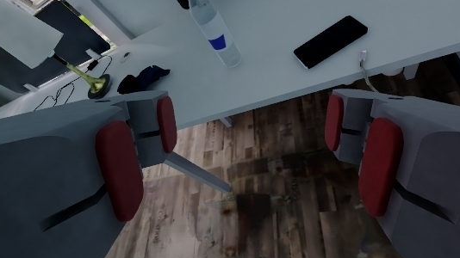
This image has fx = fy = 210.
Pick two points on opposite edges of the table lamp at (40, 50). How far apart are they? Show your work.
True size ≈ 15.7 cm
Edges: (31, 67), (54, 28)
Apparent size = √((54 - 31)² + (67 - 28)²) = 45 px
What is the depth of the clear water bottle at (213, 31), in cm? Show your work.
True size ≈ 6.0 cm
Edges: (205, 36), (225, 25)
Apparent size = √((225 - 205)² + (36 - 25)²) = 23 px
Distance from the camera = focal length × true size / apparent size = 210 × 6.0 / 23 = 54.8 cm
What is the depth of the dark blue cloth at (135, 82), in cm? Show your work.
True size ≈ 18.3 cm
Edges: (117, 90), (168, 69)
Apparent size = √((168 - 117)² + (90 - 69)²) = 55 px
Distance from the camera = focal length × true size / apparent size = 210 × 18.3 / 55 = 69.9 cm
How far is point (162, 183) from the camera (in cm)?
159.3
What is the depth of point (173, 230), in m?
1.379
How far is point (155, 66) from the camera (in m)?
0.747
